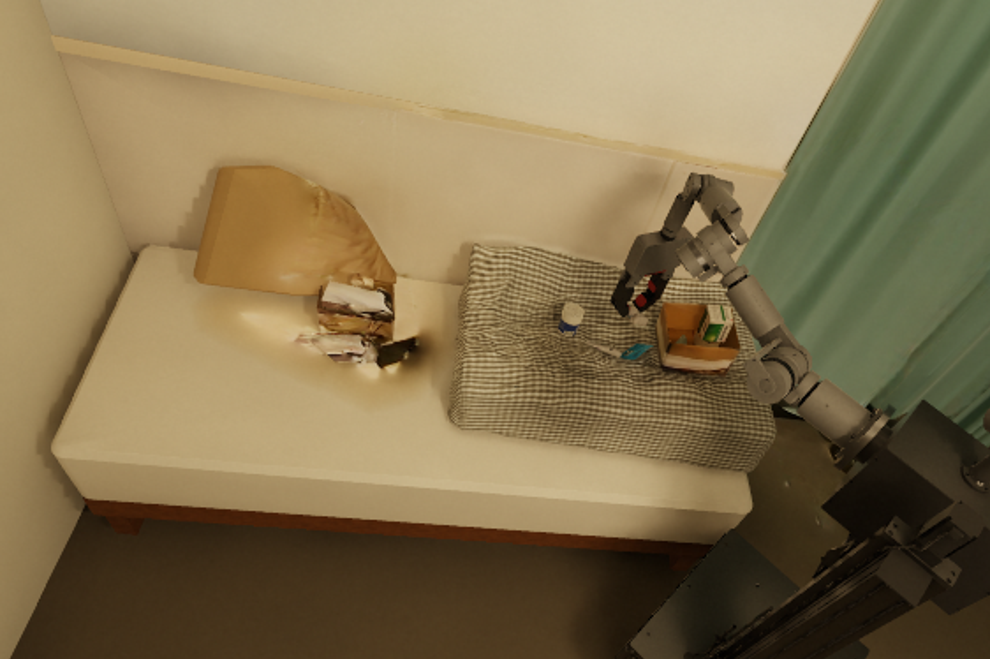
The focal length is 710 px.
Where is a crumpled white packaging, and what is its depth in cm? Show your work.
Pixel: (353, 348)
Edges: (317, 346), (378, 354)
Size in pixels = √((378 − 317)² + (354 − 346)²) = 62 px
Actual size ≈ 17.7 cm
Distance = focal length × actual size ÷ size in pixels = 710 × 17.7 ÷ 62 = 202.7 cm
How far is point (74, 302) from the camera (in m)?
1.961
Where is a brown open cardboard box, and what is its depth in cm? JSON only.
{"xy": [684, 314], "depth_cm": 218.5}
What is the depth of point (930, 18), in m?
1.767
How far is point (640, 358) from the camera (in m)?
2.102
